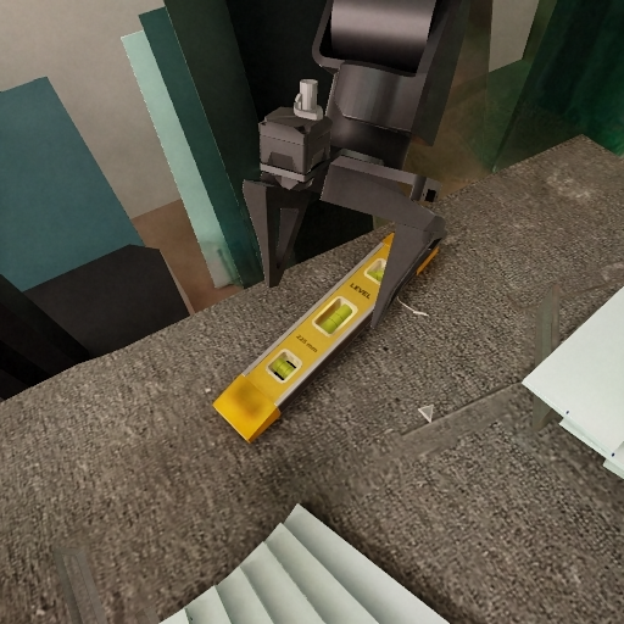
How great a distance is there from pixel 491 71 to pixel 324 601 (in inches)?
81.57

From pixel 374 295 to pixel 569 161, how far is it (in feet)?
0.853

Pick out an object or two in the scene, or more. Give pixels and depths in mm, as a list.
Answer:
- yellow spirit level (255, 395): 313 mm
- clear glass strip (66, 563): 258 mm

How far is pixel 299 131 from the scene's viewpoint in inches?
7.36

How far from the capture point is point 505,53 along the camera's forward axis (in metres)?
1.761

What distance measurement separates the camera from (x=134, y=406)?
0.336m

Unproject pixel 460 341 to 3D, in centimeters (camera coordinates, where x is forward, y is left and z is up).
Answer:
(33.9, -11.5, -2.3)

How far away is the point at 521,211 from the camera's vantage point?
404 mm

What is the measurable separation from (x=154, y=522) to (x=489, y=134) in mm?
1694

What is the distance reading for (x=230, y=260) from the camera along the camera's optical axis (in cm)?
129.1

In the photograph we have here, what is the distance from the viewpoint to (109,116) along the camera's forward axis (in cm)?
125.1

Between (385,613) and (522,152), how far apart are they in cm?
144.4

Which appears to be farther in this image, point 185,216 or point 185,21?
point 185,216

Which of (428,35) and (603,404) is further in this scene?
(603,404)

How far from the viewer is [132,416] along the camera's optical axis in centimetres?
33.2

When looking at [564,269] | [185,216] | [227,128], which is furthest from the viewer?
[185,216]

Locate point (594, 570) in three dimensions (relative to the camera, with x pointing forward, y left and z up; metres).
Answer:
(0.252, -0.163, -0.150)

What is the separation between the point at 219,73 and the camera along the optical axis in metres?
0.823
